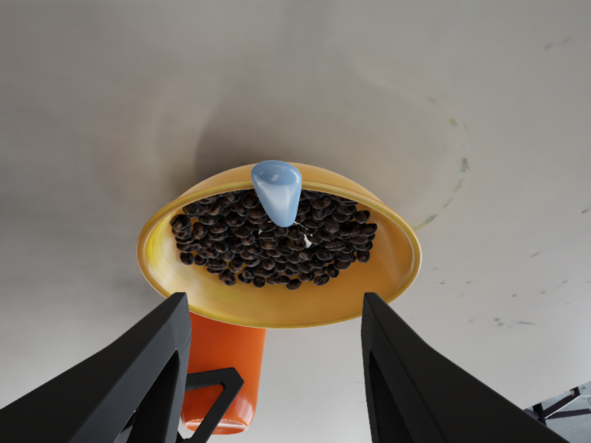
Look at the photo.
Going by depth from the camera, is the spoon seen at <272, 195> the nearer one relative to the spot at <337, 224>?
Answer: Yes
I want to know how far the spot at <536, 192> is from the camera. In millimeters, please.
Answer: 309
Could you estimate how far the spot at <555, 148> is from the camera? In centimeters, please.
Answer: 27.9
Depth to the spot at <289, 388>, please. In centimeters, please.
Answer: 60.3
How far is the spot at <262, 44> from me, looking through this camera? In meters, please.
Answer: 0.227
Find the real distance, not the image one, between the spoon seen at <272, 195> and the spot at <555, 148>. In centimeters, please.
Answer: 16.6
